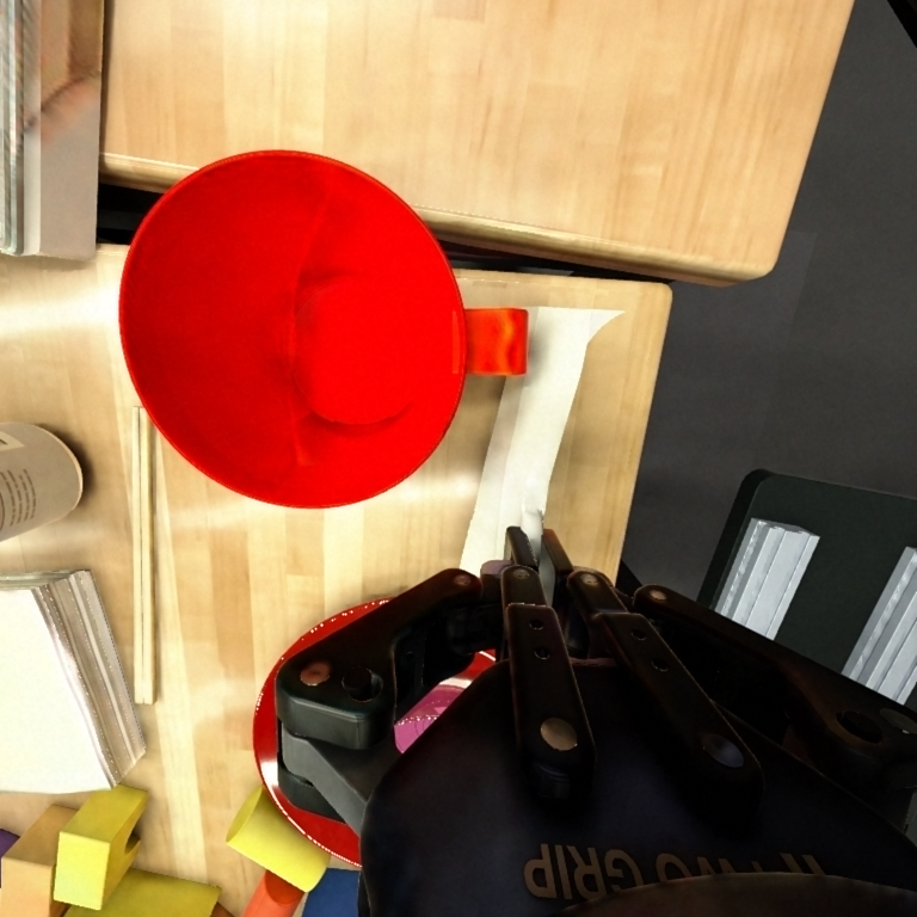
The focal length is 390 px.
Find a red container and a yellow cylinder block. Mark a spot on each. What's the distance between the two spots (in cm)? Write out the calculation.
Red container: at (351, 369), depth ≈ 23.5 cm
Yellow cylinder block: at (263, 831), depth ≈ 29.0 cm
Difference in the image plane ≈ 34.1 cm
Depth difference = 29.0 - 23.5 = 5.5 cm
Total distance = sqrt(difference in the image plane^2 + depth difference^2) = sqrt(34.1^2 + 5.5^2) = 34.5 cm
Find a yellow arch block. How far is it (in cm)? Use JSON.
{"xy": [108, 838], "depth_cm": 28.8}
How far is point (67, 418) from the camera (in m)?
0.247
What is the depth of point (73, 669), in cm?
25.9
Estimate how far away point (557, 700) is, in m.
0.068
